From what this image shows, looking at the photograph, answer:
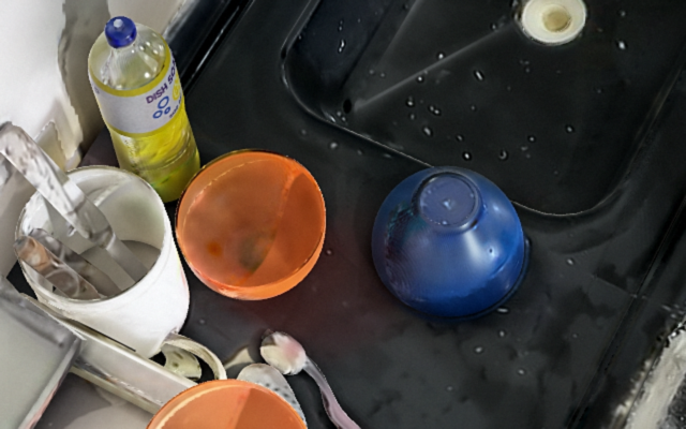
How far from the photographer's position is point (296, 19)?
157.3 centimetres

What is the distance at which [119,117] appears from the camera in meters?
1.373

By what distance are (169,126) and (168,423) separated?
11.31 inches

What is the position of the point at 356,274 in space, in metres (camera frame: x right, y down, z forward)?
(0.011, 0.048, 1.458)

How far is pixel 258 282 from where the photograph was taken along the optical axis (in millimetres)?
1448

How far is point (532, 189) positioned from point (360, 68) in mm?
192

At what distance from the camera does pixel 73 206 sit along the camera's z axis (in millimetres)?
1369

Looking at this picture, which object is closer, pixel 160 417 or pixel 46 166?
pixel 160 417

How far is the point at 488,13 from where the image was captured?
169.4 cm

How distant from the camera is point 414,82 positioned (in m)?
1.657

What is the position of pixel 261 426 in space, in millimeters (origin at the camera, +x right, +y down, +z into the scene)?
(-55, 141, 1215)

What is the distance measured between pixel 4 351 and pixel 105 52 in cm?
23.4

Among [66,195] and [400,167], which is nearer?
[66,195]

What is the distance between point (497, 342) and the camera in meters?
1.424

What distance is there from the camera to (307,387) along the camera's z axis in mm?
1415

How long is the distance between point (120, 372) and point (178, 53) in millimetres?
369

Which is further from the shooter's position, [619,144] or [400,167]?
[619,144]
